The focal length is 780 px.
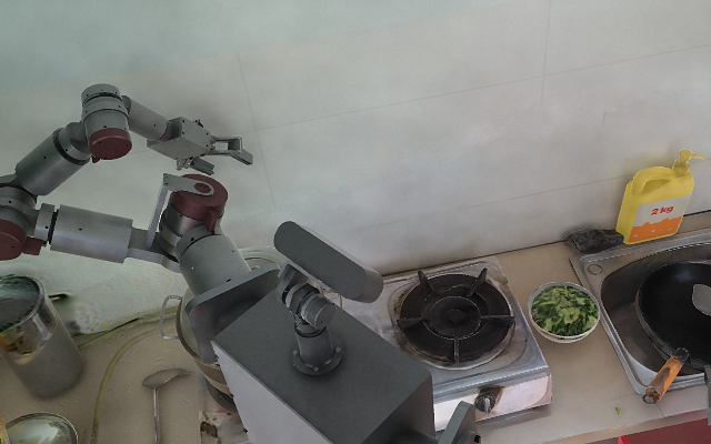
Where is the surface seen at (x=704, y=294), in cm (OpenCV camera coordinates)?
(84.6, 17.6, 187.8)

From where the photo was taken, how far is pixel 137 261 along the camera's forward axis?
1760 mm

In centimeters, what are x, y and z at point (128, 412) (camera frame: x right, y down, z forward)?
(-50.7, 42.5, 173.1)

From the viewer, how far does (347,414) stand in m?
0.99

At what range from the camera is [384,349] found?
105.5 cm

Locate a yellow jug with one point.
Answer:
(658, 208)

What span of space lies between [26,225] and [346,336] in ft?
1.98

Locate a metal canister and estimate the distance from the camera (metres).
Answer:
(32, 322), 1.621 metres

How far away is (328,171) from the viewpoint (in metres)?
1.67

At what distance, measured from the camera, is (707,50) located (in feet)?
5.33

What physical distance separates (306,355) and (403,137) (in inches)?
28.80

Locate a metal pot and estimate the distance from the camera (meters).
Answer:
[212,370], 1.480 meters

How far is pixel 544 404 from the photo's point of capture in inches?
64.64

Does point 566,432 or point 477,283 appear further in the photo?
point 477,283

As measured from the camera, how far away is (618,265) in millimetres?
1895

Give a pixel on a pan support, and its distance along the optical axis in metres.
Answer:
(410, 303), 1.720 metres

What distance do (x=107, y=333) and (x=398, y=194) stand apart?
29.96 inches

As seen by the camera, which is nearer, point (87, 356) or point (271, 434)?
point (271, 434)

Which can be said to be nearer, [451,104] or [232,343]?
[232,343]

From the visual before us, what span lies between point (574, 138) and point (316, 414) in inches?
39.84

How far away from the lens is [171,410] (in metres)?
1.72
